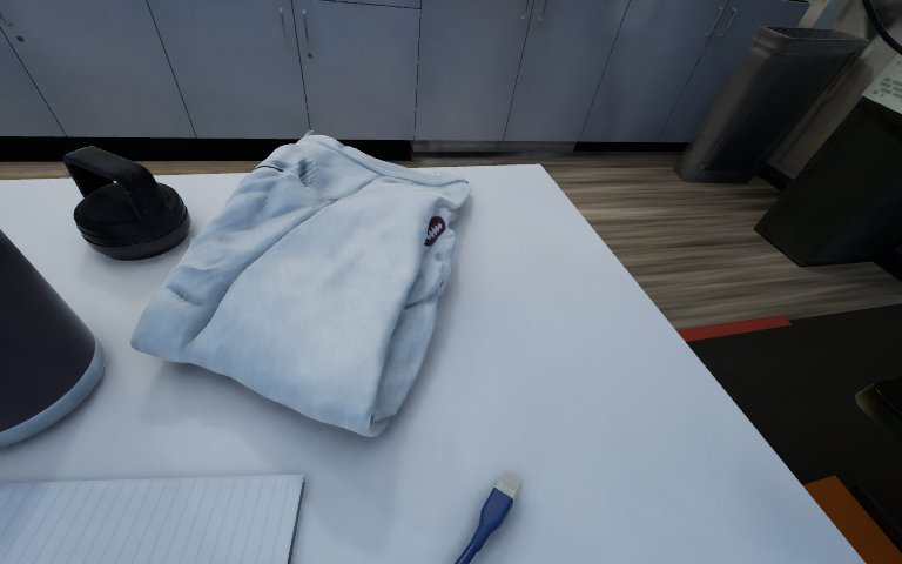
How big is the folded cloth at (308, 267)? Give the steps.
Actual size ≈ 16.9 cm
Opposite edges: (204, 227), (436, 317)
Size in pixels = √((436 − 204)² + (317 − 227)²) = 249 px
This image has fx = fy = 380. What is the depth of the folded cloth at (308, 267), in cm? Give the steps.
Distance = focal length × actual size / size in pixels = 380 × 16.9 / 249 = 25.8 cm
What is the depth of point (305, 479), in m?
0.224
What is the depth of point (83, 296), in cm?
29.5
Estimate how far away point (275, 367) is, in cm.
21.9
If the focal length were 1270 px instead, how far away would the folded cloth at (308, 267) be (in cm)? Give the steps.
Distance = focal length × actual size / size in pixels = 1270 × 16.9 / 249 = 86.2 cm
